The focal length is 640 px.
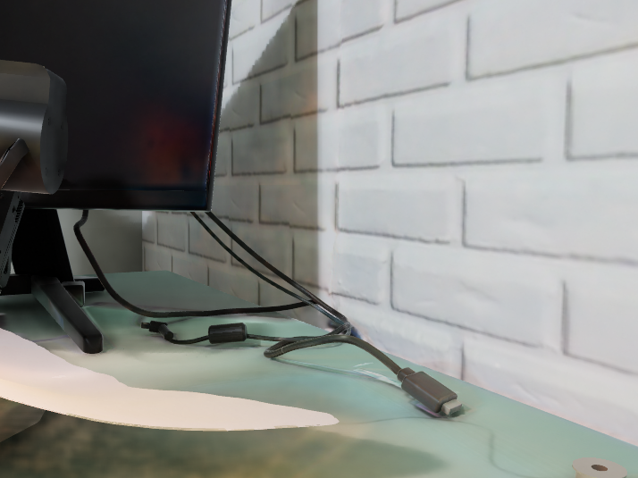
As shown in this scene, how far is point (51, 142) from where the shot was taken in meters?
0.363

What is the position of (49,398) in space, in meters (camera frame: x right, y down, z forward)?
(-0.100, 0.059, 0.237)

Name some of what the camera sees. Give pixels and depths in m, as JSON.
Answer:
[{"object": "black cable", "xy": [428, 388], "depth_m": 0.359}, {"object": "pale pink fabric", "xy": [12, 368], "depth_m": 0.338}]

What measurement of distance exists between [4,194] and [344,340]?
0.256 m

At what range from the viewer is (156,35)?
21.08 inches

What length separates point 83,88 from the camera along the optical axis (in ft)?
1.816

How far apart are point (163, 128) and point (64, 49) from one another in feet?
0.442

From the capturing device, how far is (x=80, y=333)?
48.9 cm

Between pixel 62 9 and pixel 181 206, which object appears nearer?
pixel 181 206

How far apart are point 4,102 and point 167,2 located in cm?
23.1

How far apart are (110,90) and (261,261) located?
0.688ft

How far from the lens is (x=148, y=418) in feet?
0.814

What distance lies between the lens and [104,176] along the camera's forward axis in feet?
1.749

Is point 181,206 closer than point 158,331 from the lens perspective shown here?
Yes

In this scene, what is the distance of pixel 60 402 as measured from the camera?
0.238m

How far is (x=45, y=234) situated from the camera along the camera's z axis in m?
0.665

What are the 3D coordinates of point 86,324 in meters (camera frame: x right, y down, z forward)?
(-0.185, 0.068, 0.507)
